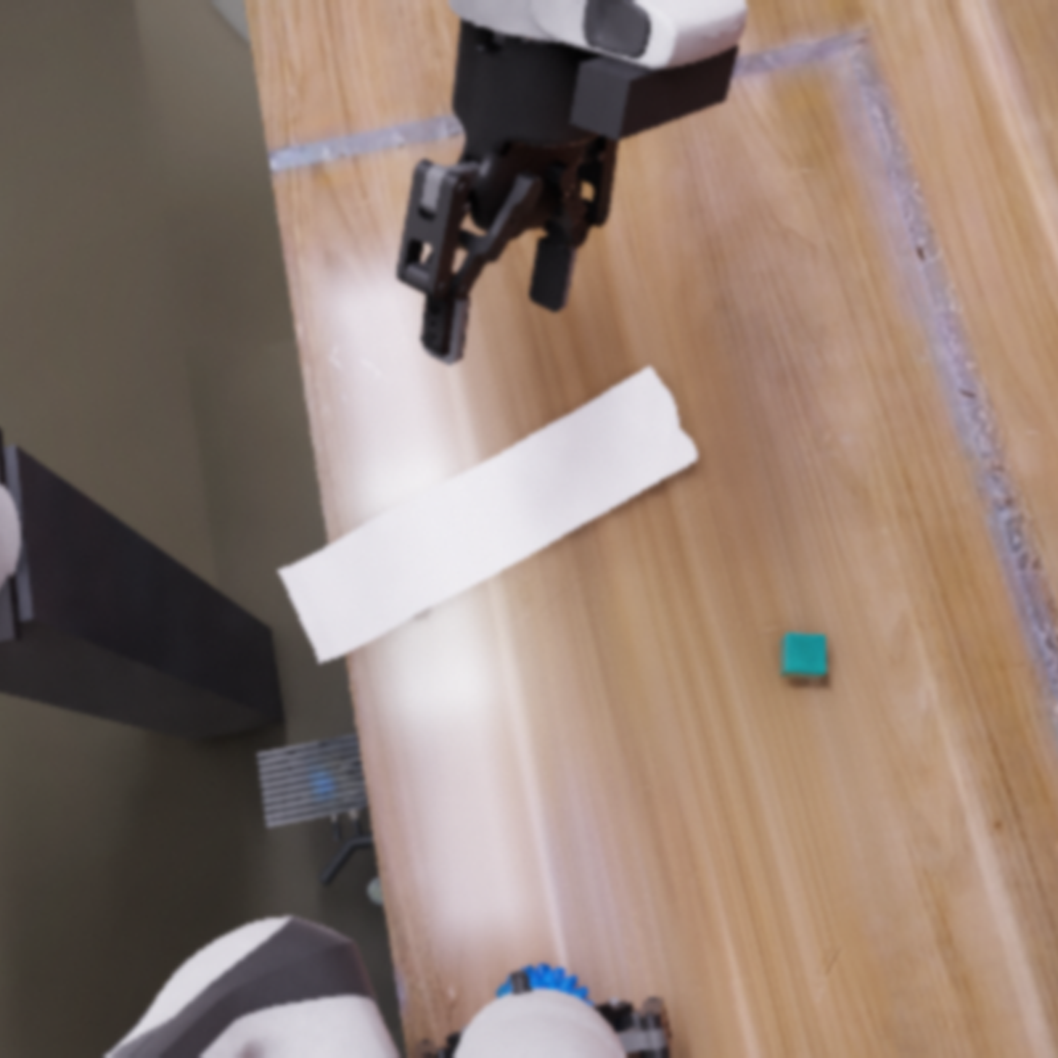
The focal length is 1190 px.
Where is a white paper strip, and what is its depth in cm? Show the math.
Location: (448, 532)
Edge pixels: (301, 618), (676, 413)
Size in pixels = √((676 − 301)² + (618 − 413)²) = 427 px
Physical size ≈ 30.8 cm
Depth = focal length × physical size / size in pixels = 1190 × 30.8 / 427 = 85.8 cm
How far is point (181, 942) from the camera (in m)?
1.67
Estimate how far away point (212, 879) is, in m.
1.68
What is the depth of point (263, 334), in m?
1.88
